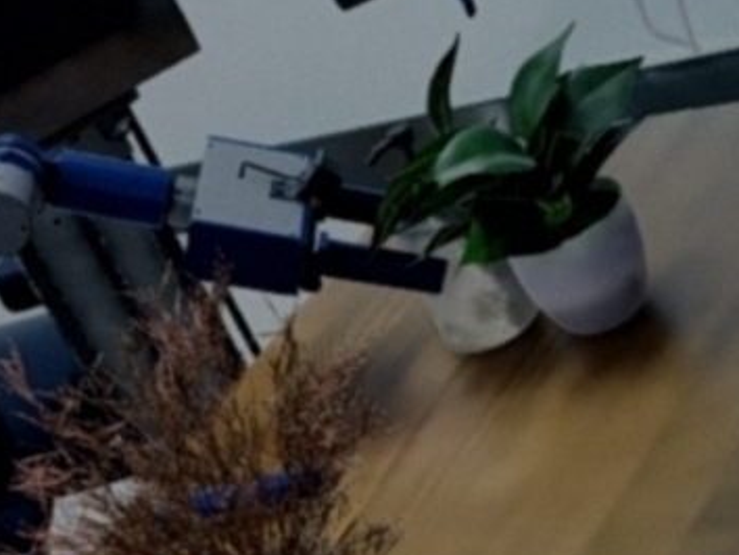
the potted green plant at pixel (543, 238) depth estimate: 1.82 meters
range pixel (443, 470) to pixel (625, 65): 0.31 meters
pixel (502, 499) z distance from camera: 1.73 meters
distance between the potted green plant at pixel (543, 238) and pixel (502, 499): 0.19 meters
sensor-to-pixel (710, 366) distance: 1.76 meters
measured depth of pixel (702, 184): 2.01 meters
